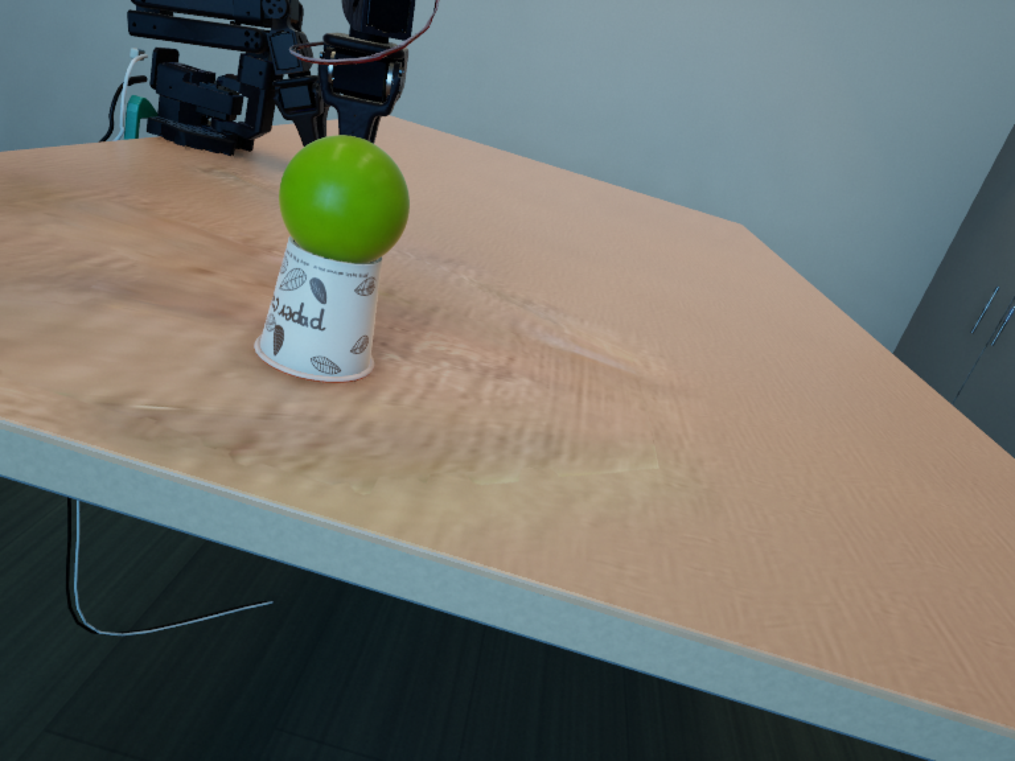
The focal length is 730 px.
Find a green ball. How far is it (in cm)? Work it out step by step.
Pixel: (332, 201)
Edges: (280, 185), (409, 211)
Span in pixels = sqrt((409 - 280)**2 + (211 - 185)**2) = 132 px
Real span ~ 6.0 cm
Depth = focal length * real span / span in pixels = 730 * 6.0 / 132 = 33.2 cm
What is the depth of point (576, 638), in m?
0.274
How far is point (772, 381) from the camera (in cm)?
58.8
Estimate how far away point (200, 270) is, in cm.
45.5
